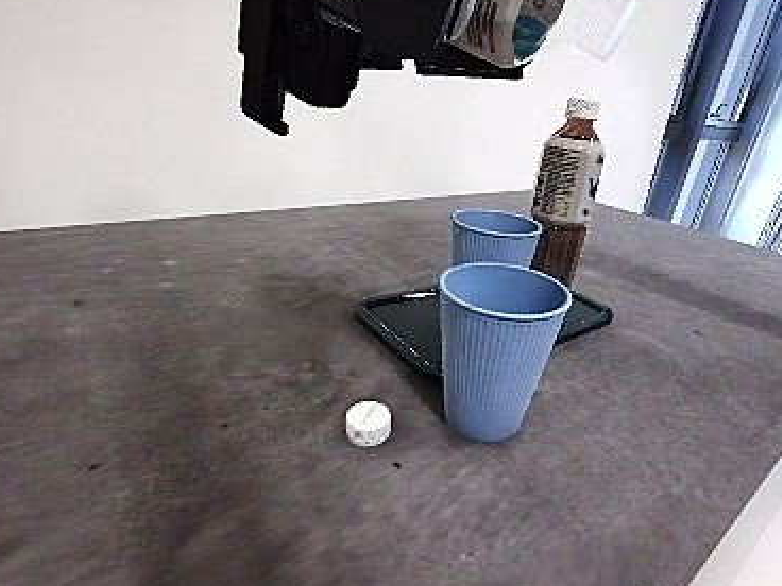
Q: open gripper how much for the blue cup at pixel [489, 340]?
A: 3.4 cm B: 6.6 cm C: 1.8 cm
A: B
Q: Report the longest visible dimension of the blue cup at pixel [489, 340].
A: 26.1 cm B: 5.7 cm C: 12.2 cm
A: C
